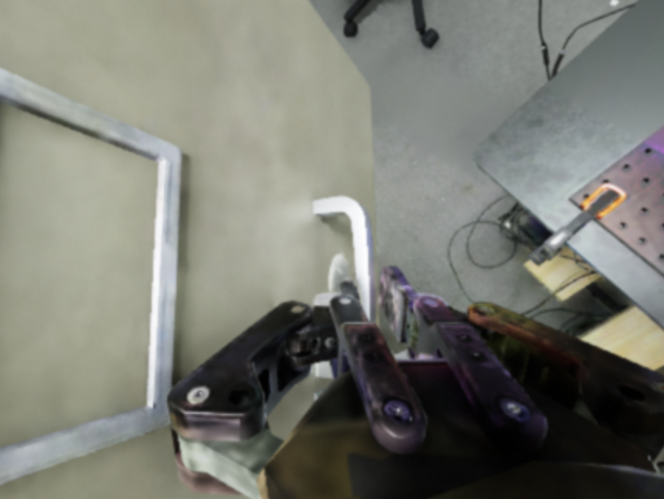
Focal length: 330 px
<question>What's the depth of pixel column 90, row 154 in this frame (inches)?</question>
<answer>3.3</answer>
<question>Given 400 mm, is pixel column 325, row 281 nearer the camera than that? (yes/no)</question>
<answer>yes</answer>
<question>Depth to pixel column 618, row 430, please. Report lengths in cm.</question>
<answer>8.5</answer>
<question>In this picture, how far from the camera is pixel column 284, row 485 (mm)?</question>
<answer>60</answer>
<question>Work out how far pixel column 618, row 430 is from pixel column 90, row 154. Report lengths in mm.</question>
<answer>152</answer>
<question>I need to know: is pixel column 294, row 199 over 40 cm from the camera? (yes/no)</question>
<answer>no</answer>
